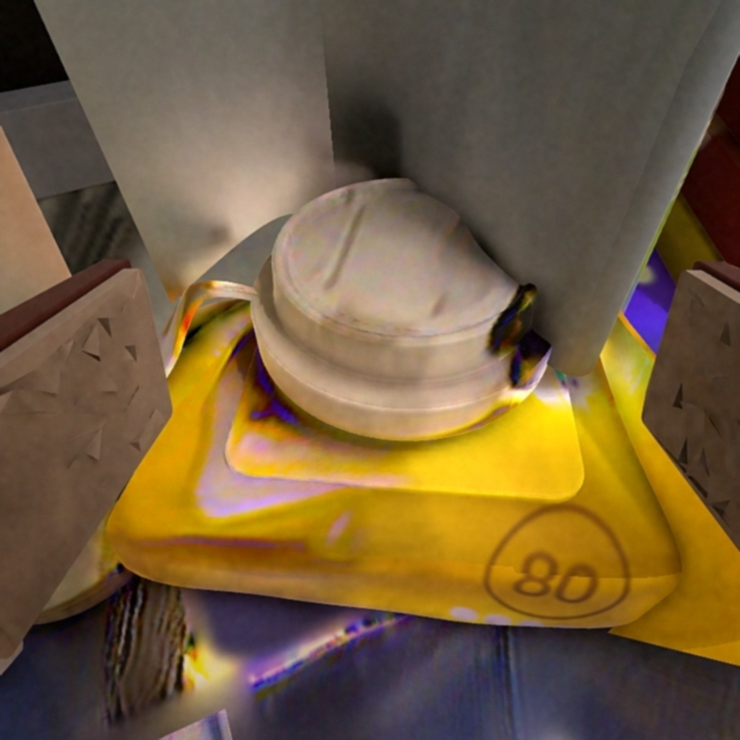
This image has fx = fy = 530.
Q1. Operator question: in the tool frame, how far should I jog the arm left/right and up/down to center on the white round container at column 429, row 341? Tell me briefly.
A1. Go 0.007 m right and 0.021 m down.

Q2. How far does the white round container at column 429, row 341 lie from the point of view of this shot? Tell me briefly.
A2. Approximately 0.123 m.

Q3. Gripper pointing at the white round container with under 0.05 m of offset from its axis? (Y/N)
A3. Y.

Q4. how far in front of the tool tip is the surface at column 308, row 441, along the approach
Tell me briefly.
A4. Roughly 0.053 m ahead of the tips.

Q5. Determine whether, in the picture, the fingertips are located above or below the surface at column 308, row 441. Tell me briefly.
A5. The fingertips appear above the surface at column 308, row 441 in the picture.

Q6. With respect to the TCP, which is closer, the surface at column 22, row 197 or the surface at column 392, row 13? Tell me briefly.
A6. The nearer one: the surface at column 22, row 197.

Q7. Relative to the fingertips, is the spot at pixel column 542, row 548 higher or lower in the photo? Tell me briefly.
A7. In the photo, the spot at pixel column 542, row 548 appears lower than the fingertips.

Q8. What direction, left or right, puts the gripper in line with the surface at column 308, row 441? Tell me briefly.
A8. Left, I think.

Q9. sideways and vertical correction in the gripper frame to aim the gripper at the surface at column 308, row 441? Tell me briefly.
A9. Move the gripper 0.023 m left and 0.055 m down.

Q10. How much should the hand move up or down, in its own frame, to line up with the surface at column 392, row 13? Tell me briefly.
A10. You'd move 0.048 m up.

